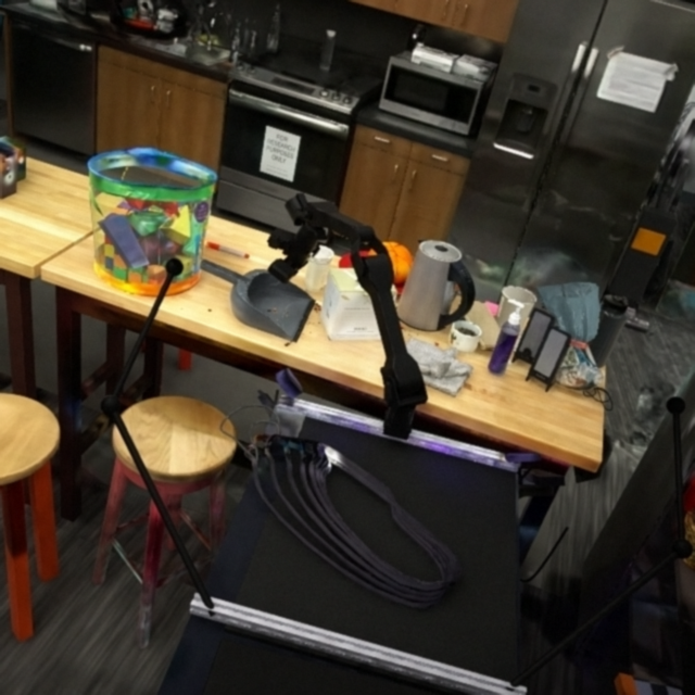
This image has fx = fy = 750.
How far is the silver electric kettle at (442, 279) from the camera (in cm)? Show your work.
Physical span ≈ 24.5 cm
Opposite edges: (426, 331), (454, 246)
Apparent span = √((454 − 426)² + (331 − 246)²) = 89 px
Distance from the camera = focal length × physical span ÷ apparent span = 750 × 24.5 ÷ 89 = 206.5 cm
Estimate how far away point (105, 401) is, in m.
1.297
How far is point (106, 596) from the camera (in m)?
2.329
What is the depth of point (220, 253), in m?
2.264
